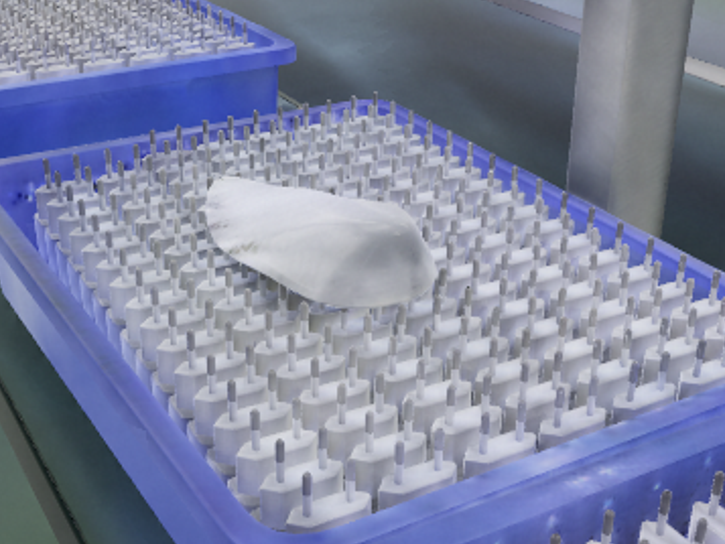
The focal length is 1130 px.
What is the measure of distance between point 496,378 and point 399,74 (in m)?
0.765

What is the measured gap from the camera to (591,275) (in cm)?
59.3

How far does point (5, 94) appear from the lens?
34.80 inches

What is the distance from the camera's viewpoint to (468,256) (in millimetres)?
668

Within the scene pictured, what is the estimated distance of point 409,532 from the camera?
0.410m

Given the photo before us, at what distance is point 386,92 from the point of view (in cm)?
116.9

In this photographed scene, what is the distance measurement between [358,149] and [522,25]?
2.431 feet

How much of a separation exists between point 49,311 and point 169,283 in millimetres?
63

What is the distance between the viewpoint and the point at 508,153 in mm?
1011

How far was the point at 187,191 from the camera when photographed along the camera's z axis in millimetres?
722

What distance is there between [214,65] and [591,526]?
63.5 centimetres

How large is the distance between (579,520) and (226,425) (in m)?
0.152

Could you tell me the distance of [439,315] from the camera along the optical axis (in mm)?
546

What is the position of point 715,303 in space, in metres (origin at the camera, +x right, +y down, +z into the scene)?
(0.183, 0.016, 0.580)

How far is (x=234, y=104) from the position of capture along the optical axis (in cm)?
100.9

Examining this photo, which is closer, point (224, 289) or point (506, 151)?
point (224, 289)

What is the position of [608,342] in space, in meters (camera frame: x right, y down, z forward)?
(0.126, 0.036, 0.574)

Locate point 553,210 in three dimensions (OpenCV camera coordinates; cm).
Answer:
(12.1, -3.9, 71.4)

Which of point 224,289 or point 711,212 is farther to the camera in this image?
point 711,212

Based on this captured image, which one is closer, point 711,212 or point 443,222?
point 443,222

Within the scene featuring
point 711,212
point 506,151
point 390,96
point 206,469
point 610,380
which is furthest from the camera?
point 390,96

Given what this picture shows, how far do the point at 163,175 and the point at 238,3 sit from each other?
87.6cm

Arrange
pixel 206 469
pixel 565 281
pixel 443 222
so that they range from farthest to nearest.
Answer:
pixel 443 222
pixel 565 281
pixel 206 469
